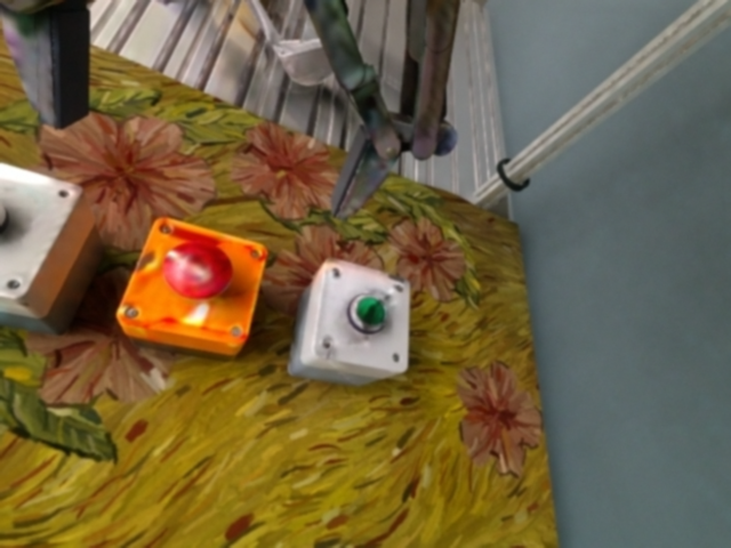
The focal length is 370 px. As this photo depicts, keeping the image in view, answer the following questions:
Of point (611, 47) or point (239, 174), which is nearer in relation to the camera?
point (239, 174)

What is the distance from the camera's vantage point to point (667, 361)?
329 mm

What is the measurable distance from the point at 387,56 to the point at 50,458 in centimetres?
58.0

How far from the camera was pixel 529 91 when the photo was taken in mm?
601

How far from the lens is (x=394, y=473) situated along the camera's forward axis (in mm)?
311

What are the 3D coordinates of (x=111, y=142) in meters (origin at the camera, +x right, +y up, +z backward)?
(-0.220, 0.114, -0.320)

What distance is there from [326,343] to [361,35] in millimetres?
488

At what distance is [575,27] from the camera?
540mm

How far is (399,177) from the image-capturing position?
0.450 metres

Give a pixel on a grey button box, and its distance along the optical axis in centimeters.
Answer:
(332,344), 24.9 centimeters

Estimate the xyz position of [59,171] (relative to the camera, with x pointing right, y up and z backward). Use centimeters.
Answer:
(-24.3, 8.1, -29.4)

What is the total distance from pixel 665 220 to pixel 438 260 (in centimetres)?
22.1

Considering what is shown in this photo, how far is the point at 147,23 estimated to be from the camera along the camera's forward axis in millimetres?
387

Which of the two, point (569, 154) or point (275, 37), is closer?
point (275, 37)

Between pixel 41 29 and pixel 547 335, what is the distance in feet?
1.613

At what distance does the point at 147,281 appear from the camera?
229 millimetres

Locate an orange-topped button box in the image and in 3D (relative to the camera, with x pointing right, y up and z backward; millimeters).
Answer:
[199,305], at (-106, -20, -236)

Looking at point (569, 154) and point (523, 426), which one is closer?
point (523, 426)

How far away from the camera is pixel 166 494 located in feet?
0.800
